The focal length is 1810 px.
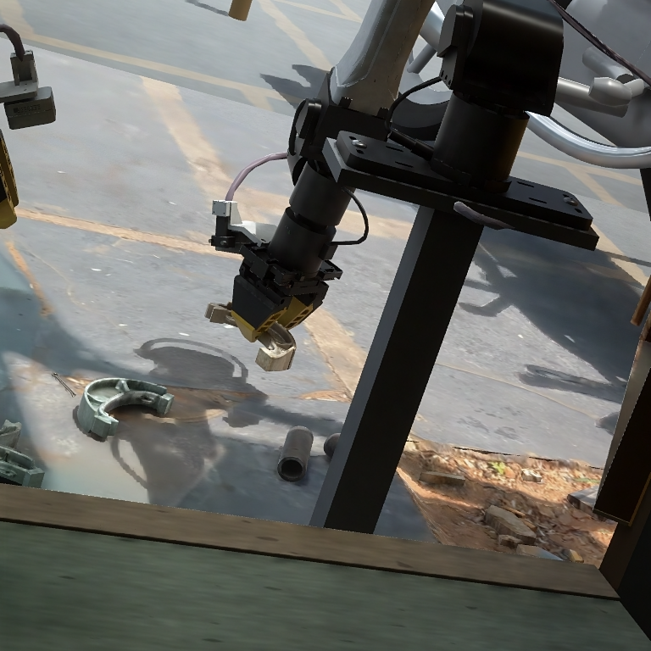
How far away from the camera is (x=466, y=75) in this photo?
1372 millimetres

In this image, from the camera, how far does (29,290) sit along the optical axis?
2003mm

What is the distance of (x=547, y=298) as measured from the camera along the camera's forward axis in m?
2.592

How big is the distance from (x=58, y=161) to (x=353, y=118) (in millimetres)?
815

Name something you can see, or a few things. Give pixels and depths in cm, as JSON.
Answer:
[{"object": "dark tube", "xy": [300, 435], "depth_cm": 179.6}, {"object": "brown brake shoe", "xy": [278, 358], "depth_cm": 181.3}, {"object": "grey brake shoe", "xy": [105, 425], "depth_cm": 169.9}]

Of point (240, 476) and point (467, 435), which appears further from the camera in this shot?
point (467, 435)

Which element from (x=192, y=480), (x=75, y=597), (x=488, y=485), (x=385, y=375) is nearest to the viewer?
(x=75, y=597)

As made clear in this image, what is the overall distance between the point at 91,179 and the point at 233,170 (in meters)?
0.313

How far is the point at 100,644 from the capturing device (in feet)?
3.556

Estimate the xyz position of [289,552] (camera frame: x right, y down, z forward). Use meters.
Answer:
(-0.025, 0.159, 1.264)

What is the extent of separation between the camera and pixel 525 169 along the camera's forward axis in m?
3.311

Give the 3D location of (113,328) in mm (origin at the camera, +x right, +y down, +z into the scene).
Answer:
(-232, 3, 1976)

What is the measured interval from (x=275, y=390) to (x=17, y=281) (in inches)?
12.55

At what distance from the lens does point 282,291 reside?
1.828 m

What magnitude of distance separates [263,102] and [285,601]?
79.98 inches

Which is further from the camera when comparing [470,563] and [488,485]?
[488,485]

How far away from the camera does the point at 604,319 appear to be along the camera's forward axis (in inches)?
101.87

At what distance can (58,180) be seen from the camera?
2.396 metres
